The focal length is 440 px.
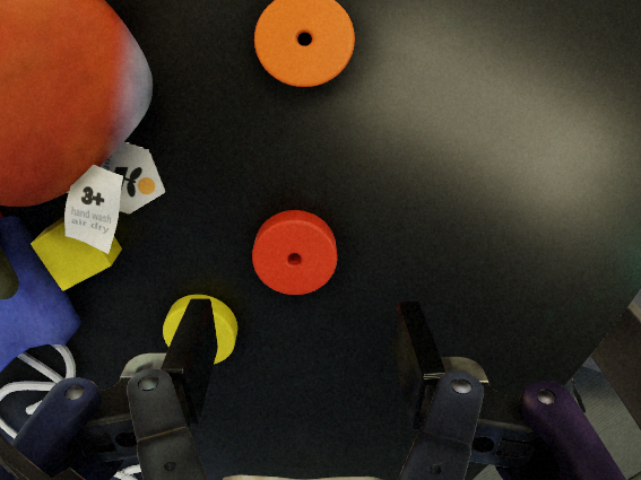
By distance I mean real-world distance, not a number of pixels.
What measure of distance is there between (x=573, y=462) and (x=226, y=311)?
15.3 cm

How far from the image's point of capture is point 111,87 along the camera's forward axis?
112 mm

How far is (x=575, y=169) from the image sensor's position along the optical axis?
172 mm

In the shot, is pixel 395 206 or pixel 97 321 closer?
pixel 395 206

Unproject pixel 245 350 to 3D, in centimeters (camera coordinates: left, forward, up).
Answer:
(3.7, 20.9, -5.4)

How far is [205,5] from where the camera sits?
5.56 inches

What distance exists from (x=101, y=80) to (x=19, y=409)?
0.804ft

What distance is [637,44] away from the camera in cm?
14.6

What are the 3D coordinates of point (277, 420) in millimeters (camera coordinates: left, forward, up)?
(24, 231, -101)

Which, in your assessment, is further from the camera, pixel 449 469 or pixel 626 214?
pixel 626 214

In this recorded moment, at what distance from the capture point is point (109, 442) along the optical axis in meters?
0.094

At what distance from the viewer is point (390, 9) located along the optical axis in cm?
14.4

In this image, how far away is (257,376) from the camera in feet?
0.709

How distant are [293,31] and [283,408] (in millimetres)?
186

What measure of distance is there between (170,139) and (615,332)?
527mm

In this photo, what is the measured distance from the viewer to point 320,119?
16.2 cm

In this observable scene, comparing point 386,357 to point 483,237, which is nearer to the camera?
point 483,237
